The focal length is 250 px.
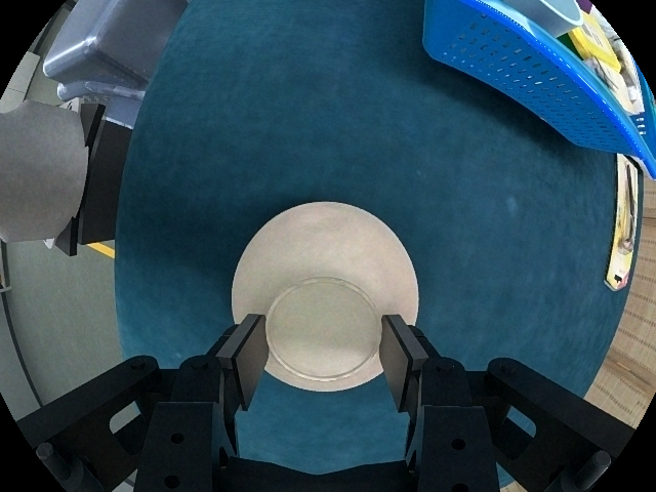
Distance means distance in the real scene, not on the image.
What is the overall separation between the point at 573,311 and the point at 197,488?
345 mm

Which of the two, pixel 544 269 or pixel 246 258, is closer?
pixel 246 258

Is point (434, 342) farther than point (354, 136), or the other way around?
point (434, 342)

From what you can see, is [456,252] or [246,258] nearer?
[246,258]

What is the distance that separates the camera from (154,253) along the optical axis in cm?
17.5

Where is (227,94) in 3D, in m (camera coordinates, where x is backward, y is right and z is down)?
(-0.158, -0.079, -0.119)

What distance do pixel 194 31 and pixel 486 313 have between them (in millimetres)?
374

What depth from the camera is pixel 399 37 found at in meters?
0.148

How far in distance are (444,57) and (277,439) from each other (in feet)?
1.248

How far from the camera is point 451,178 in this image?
0.539 ft

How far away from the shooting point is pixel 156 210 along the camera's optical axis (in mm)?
171

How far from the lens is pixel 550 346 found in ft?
0.605

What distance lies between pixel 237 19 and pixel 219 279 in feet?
0.761

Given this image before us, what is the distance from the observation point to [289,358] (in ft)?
0.331

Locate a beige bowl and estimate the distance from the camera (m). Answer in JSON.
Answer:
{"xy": [339, 310], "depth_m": 0.098}

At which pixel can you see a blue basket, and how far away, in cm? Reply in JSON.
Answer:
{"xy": [444, 21], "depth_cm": 9.2}

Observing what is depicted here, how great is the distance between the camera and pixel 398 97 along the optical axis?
0.157 m

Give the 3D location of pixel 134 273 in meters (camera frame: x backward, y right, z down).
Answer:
(-0.178, -0.178, 0.025)

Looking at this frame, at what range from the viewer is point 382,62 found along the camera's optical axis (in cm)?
15.3
